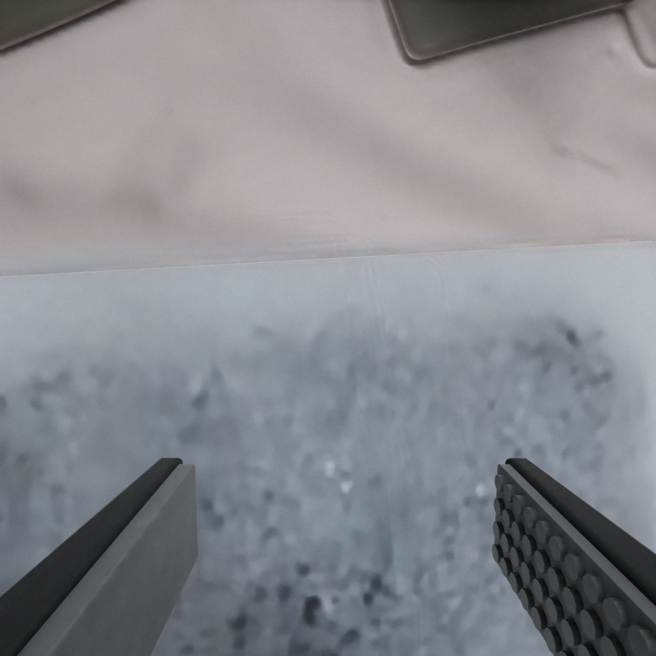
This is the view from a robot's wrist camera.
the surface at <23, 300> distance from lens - 154 millimeters.
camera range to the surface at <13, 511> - 148 millimeters.
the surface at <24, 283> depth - 154 millimeters.
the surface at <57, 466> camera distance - 150 millimeters.
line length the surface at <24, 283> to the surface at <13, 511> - 82 millimeters.
